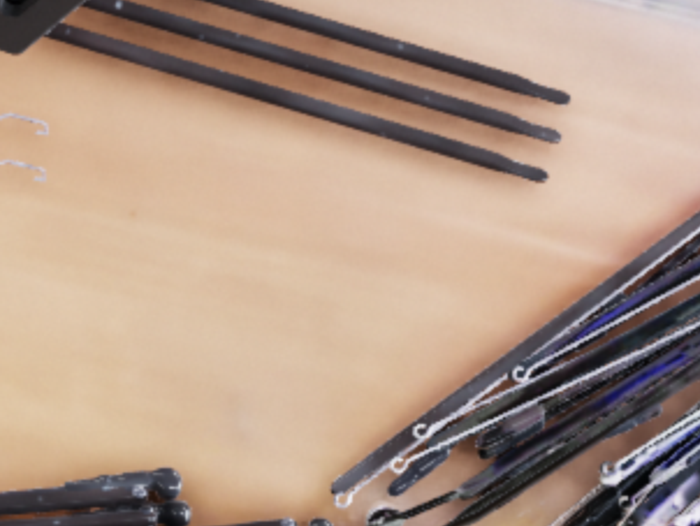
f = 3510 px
Operator: Could you tell me how far apart the point at column 47, row 503 and the long black rod at column 511, row 126 really are?
A. 404 mm B. 875 mm C. 187 mm D. 1894 mm
Robot: C
Operator: Say how far the point at column 17, row 117 is from the point at column 566, row 364.
A. 173 mm B. 111 mm
Robot: A
Operator: Tell me if the point at column 17, row 117 is beyond 2000 mm from the camera.
A. Yes B. No
Robot: B
Operator: From where this photo was taken, how far away is the point at column 608, row 506?
A. 569 mm B. 2998 mm C. 1723 mm D. 990 mm
Robot: D
Operator: Are the camera and the long black rod at column 511, row 126 separated by more than 1800 mm?
A. Yes B. No
Robot: B
Operator: how far away is the point at column 548, row 443 from the camera in this shot
A. 520 mm B. 998 mm
Robot: B
Operator: Looking at this photo, what's the depth of the point at column 659, row 246?
A. 522 mm B. 2040 mm C. 4032 mm D. 1032 mm
Robot: D
Operator: How far does the point at column 608, row 506 sit from the point at column 659, row 246?
A. 150 mm B. 86 mm
Robot: B
